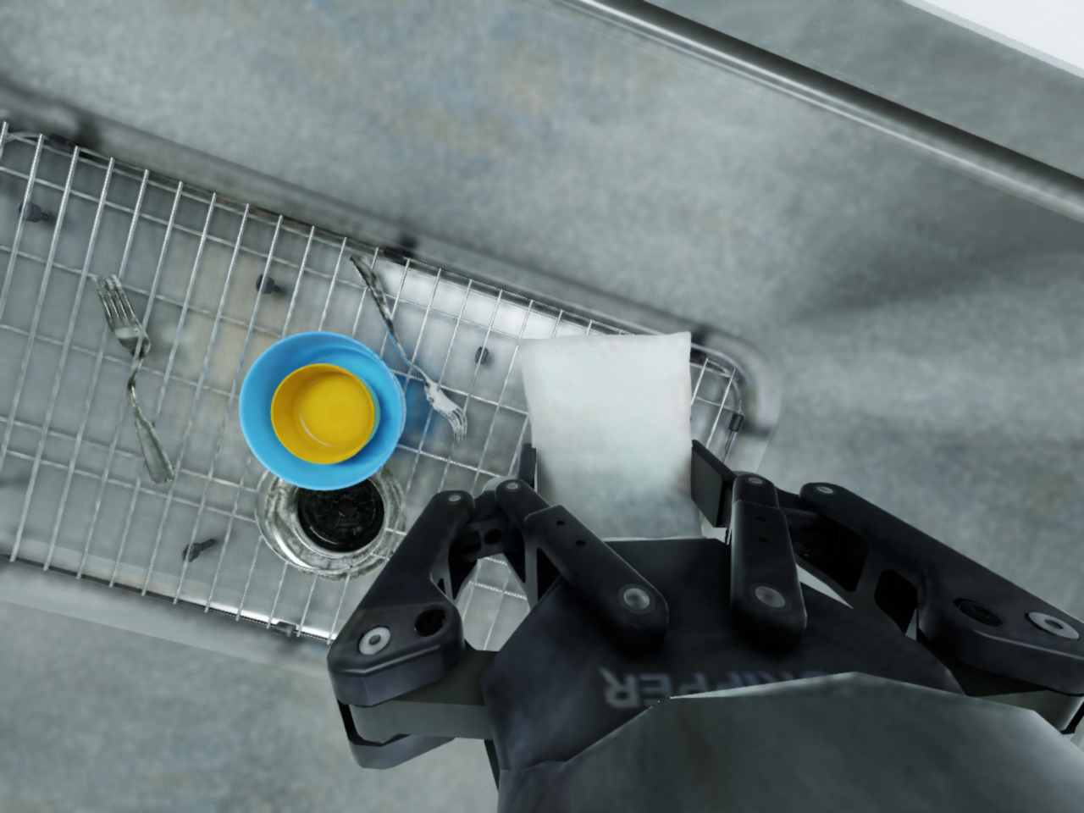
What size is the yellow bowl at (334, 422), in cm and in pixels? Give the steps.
Real size ≈ 8.0 cm
Opposite edges: (287, 449), (360, 376)
Size in the image = √((360 − 287)² + (449 − 376)²) = 103 px
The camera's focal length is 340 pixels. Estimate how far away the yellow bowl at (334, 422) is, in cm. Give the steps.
Depth = focal length × real size ÷ size in the image = 340 × 8.0 ÷ 103 = 26.4 cm
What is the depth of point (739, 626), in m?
0.07
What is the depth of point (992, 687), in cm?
6.1
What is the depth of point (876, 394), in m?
0.21
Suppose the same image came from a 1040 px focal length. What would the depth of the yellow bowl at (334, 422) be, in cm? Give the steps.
Depth = focal length × real size ÷ size in the image = 1040 × 8.0 ÷ 103 = 80.8 cm
